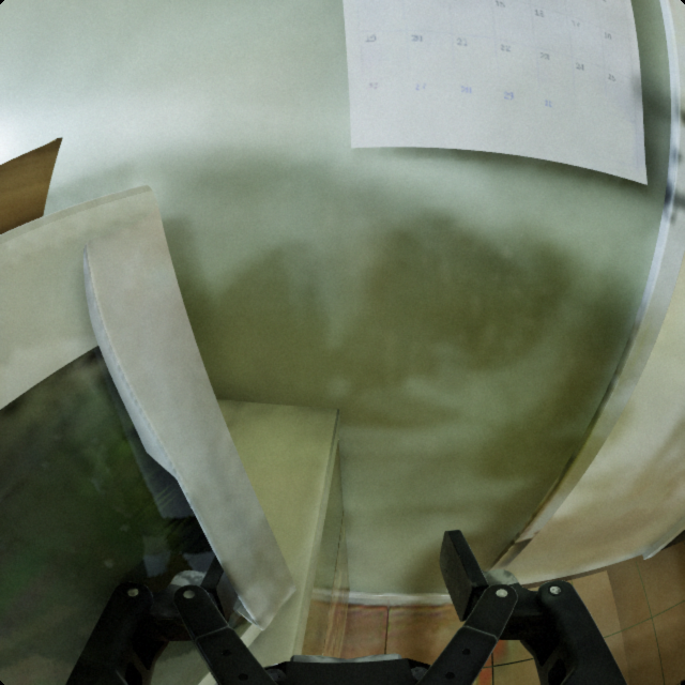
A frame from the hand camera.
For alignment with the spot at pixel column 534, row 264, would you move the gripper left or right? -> Right.
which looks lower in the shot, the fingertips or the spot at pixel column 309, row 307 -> The fingertips.
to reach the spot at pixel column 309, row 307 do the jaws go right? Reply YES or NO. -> NO.
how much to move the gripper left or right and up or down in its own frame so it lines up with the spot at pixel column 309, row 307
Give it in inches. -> 1.5 inches to the left, 4.1 inches up.
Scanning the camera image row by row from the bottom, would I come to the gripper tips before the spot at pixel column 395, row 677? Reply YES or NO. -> NO.
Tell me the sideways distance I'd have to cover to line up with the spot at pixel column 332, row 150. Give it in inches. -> 0.4 inches to the left.
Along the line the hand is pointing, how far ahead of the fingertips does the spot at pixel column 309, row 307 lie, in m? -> About 0.236 meters.
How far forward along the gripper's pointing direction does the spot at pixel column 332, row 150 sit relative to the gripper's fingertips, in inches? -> About 6.3 inches.
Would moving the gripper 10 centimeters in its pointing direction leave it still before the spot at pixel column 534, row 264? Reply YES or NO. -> YES.
